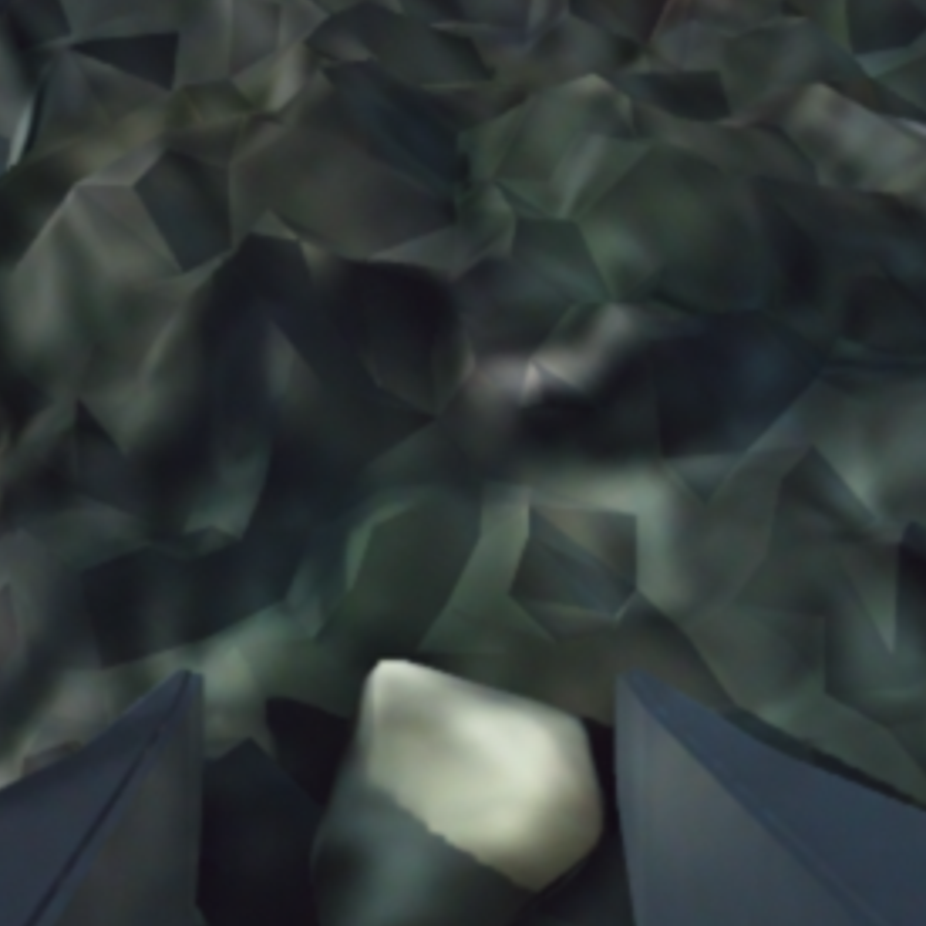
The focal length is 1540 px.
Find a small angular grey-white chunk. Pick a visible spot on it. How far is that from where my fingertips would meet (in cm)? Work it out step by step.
Where the fingertips would meet: pixel (408, 735), depth ≈ 14.6 cm
Small angular grey-white chunk: pixel (516, 803), depth ≈ 14.1 cm
Forward = object depth - fingertip depth = 14.1 - 14.6 = -0.5 cm
Right of the fingertips ≈ 1.0 cm
Down from the fingertips ≈ 0.5 cm
Straight-line distance = sqrt(forward^2 + right^2 + down^2) = sqrt((-0.5)^2 + 1.0^2 + 0.5^2) = 1.2 cm
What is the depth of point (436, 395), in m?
0.175
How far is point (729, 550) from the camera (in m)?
0.166
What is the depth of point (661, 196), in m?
0.190
